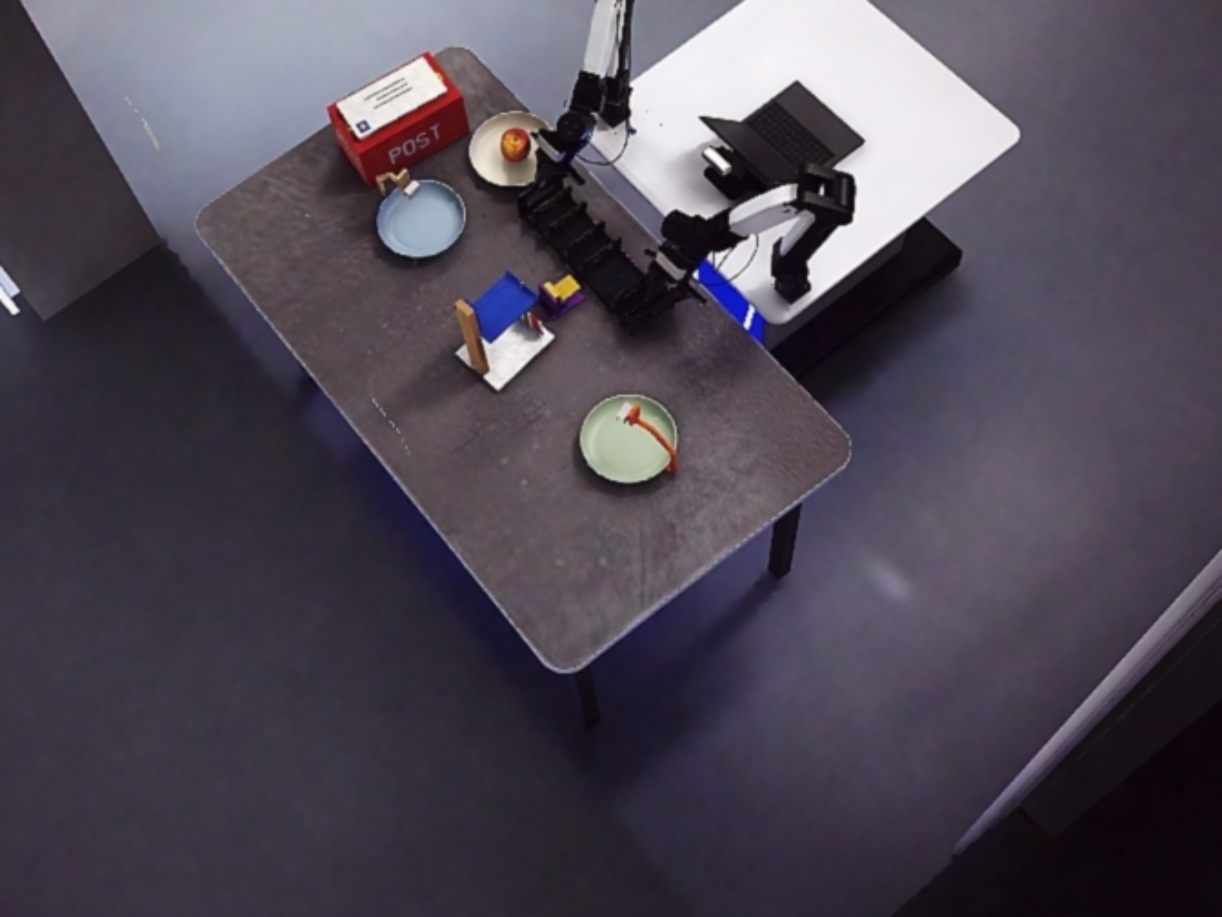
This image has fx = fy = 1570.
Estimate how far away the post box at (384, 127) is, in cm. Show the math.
Actual size ~ 29.8 cm
Opposite edges: (343, 151), (456, 87)
Size in pixels = sqrt((456 - 343)**2 + (151 - 87)**2) = 130 px
Distance = focal length * actual size / size in pixels = 1570 * 29.8 / 130 = 359.9 cm
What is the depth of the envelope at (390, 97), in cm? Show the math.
Actual size ~ 22.0 cm
Opposite edges: (347, 121), (434, 74)
Size in pixels = sqrt((434 - 347)**2 + (121 - 74)**2) = 99 px
Distance = focal length * actual size / size in pixels = 1570 * 22.0 / 99 = 348.9 cm
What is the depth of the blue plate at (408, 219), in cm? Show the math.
Actual size ~ 19.5 cm
Opposite edges: (376, 219), (465, 219)
Size in pixels = 465 - 376 = 89 px
Distance = focal length * actual size / size in pixels = 1570 * 19.5 / 89 = 344.0 cm
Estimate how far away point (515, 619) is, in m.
3.058
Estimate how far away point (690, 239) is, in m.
3.113
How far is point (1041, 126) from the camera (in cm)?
429.0
